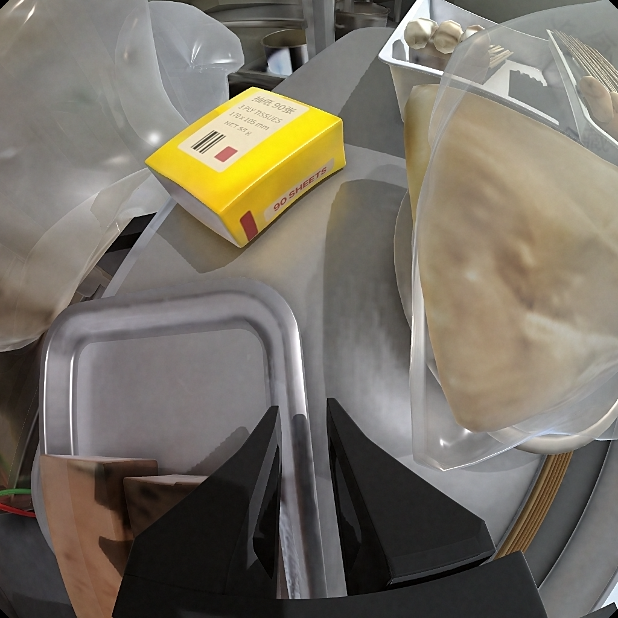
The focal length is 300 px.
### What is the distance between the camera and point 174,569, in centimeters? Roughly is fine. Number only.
3

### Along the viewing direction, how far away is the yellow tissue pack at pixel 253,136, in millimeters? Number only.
160

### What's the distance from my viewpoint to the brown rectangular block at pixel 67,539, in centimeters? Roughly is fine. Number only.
8

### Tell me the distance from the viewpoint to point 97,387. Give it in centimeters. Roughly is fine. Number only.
16

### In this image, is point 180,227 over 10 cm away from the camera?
Yes

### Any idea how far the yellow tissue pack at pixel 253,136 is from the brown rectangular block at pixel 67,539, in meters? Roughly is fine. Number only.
0.26

